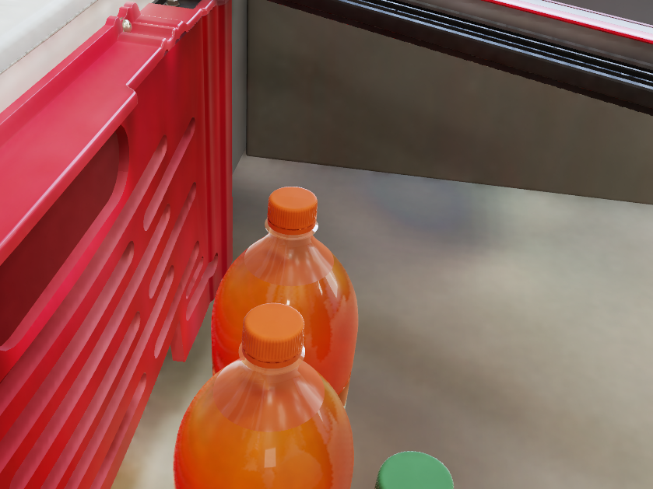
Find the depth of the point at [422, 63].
Approx. 112.6 centimetres.
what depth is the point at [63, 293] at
Approx. 41.2 centimetres.
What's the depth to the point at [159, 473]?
Approx. 72.5 centimetres.
